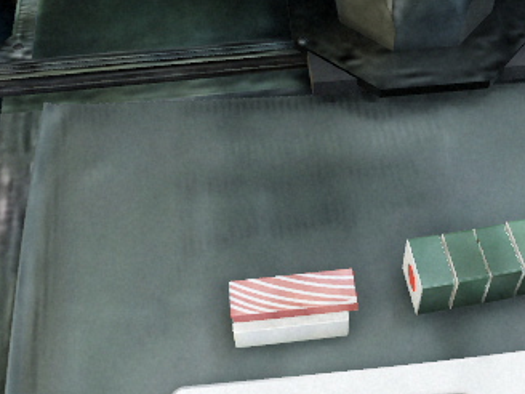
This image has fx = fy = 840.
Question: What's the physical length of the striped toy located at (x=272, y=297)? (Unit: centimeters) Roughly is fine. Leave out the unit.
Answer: 8

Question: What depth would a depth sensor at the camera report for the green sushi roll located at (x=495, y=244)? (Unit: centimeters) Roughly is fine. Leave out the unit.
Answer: 53

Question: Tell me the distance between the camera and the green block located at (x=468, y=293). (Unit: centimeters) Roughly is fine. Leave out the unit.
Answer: 53

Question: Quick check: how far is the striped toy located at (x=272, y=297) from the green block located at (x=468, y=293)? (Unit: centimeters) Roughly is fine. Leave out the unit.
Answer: 12

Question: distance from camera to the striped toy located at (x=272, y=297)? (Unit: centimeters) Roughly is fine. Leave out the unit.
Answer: 51

